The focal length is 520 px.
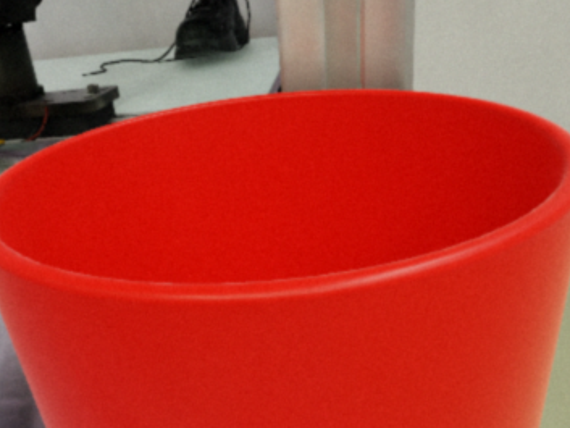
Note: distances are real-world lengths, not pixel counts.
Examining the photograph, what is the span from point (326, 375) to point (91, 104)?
16.85 inches

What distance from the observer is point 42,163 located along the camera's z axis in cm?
8.5

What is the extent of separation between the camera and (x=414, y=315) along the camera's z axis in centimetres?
4.4

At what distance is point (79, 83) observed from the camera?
76.0 centimetres

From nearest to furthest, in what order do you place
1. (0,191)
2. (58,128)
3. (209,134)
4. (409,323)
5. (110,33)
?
1. (409,323)
2. (0,191)
3. (209,134)
4. (58,128)
5. (110,33)

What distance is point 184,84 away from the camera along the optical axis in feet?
2.13

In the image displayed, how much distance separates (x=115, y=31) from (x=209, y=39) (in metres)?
0.49

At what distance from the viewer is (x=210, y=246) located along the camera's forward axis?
0.400 ft

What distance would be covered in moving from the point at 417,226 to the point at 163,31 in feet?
3.93

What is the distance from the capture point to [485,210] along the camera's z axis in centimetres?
9.4

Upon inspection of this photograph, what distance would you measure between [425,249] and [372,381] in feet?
0.23

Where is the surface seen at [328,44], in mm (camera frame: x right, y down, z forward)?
(11, -42, 131)

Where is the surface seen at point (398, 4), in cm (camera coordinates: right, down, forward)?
(2.5, -4.6, 11.8)

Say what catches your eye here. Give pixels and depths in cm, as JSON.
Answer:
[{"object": "black shoe", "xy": [213, 13], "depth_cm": 85.5}, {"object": "red cup", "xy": [265, 238], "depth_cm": 12.5}]

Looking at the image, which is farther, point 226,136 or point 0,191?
point 226,136

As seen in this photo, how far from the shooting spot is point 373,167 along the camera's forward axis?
0.369 feet

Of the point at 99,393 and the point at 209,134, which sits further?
the point at 209,134

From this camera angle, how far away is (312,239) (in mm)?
125
